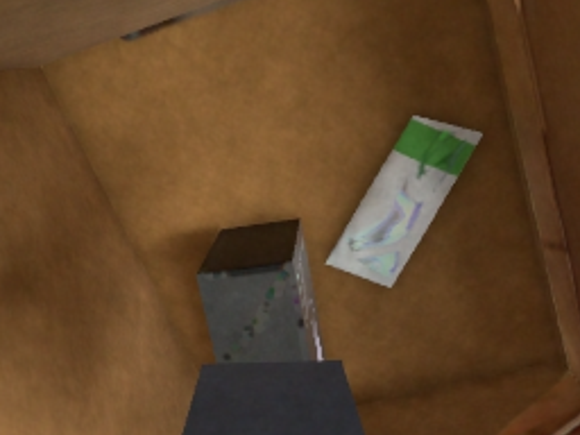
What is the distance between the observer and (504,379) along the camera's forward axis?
507mm

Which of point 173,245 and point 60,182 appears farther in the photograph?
point 173,245

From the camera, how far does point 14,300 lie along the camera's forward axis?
1.030ft

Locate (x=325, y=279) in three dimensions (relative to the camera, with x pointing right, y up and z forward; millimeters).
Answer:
(30, -57, 497)

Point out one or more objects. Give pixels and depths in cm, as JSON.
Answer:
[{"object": "dark grey box", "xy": [236, 295], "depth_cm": 39.5}]

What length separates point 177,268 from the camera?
0.50 metres

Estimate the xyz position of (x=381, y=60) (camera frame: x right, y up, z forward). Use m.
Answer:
(0.069, 0.118, 0.444)

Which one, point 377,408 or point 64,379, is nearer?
point 64,379

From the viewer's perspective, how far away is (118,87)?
45.7 centimetres

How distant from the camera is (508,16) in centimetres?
38.4

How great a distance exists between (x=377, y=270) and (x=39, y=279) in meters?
0.26

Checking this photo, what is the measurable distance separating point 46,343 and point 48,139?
0.17 meters

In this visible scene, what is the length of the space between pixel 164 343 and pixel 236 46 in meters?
0.26

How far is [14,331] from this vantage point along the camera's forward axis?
0.997 feet

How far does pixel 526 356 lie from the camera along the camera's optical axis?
0.51 m

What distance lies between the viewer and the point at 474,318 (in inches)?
19.77

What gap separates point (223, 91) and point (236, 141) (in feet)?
0.13

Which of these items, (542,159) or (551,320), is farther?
(551,320)
